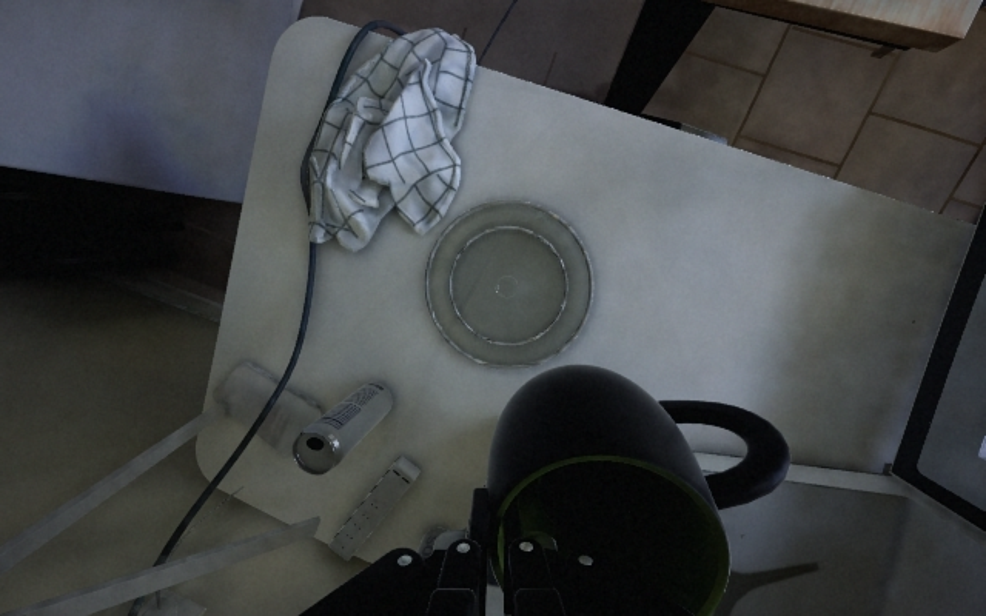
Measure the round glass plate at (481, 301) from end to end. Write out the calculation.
True size ≈ 23.2 cm
Endpoints: (509, 200), (509, 369)
Size in the image = 369 - 200 = 169 px
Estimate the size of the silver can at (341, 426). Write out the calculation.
True size ≈ 15.4 cm
Endpoints: (300, 467), (383, 385)
Size in the image = √((383 - 300)² + (467 - 385)²) = 117 px
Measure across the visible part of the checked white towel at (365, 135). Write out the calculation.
True size ≈ 17.3 cm
Endpoints: (318, 129), (452, 148)
Size in the image = √((452 - 318)² + (148 - 129)²) = 135 px
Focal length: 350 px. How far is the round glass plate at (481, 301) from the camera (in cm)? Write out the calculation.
Depth = focal length · true size / size in the image = 350 · 23.2 / 169 = 48.0 cm
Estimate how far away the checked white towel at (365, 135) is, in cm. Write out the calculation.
Depth = focal length · true size / size in the image = 350 · 17.3 / 135 = 44.9 cm
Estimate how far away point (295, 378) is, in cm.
56.7
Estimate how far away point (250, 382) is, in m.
0.570
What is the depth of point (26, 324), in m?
0.951
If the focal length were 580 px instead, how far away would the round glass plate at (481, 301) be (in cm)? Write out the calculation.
Depth = focal length · true size / size in the image = 580 · 23.2 / 169 = 79.6 cm
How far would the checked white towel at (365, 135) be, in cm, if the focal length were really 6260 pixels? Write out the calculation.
Depth = focal length · true size / size in the image = 6260 · 17.3 / 135 = 802.2 cm
